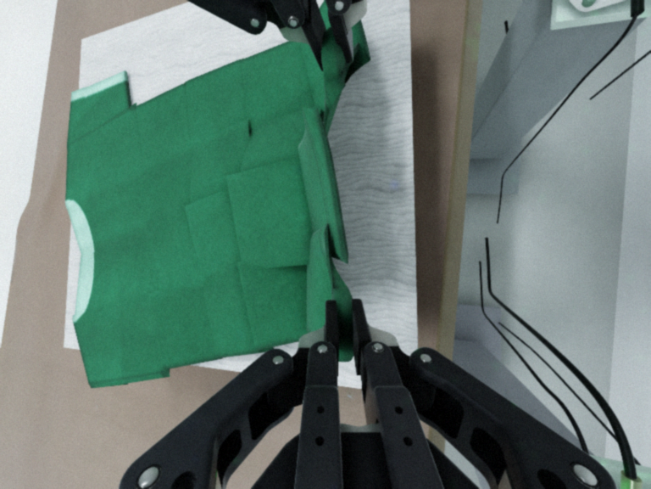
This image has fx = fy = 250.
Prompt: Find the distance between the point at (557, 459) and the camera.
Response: 69 millimetres

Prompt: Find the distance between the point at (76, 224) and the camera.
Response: 323 millimetres

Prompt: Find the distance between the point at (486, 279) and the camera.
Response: 933 millimetres

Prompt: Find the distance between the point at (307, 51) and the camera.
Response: 241 millimetres

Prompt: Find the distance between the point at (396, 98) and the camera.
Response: 223 millimetres

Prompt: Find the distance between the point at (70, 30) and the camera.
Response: 500 millimetres

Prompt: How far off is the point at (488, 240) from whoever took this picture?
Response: 938 millimetres

